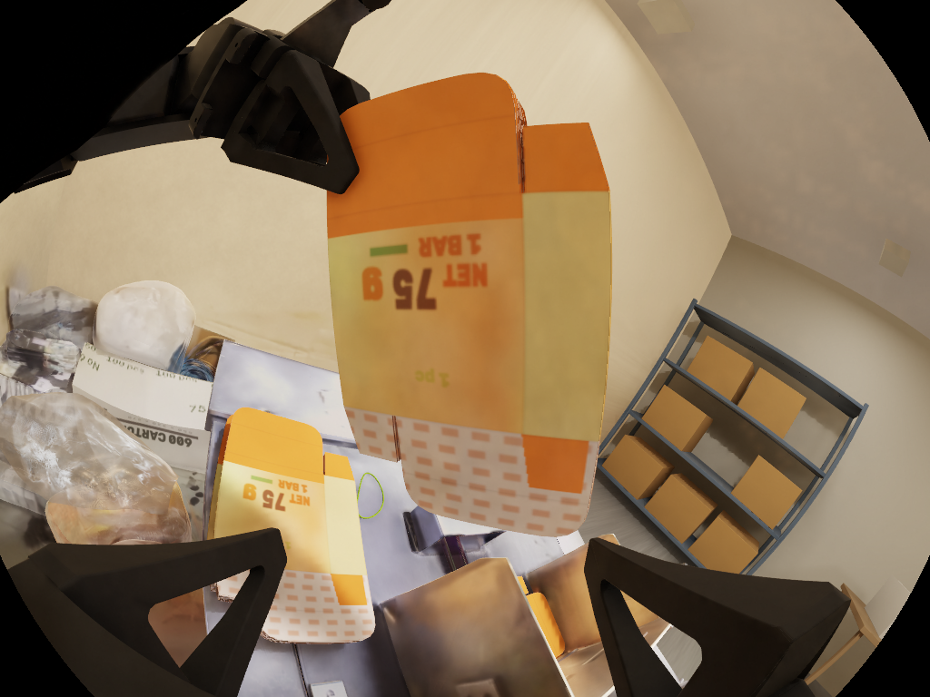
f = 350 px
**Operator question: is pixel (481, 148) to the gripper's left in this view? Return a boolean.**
False

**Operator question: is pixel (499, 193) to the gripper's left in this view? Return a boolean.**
False

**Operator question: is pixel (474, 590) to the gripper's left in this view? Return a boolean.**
False

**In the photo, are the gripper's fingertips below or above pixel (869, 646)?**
Above

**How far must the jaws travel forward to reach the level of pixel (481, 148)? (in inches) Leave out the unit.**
1.3

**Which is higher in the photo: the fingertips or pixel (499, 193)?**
Pixel (499, 193)

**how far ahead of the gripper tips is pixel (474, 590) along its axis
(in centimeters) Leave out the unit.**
8.8

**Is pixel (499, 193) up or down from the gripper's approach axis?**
up

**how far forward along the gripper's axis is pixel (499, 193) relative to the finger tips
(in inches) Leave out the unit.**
1.3

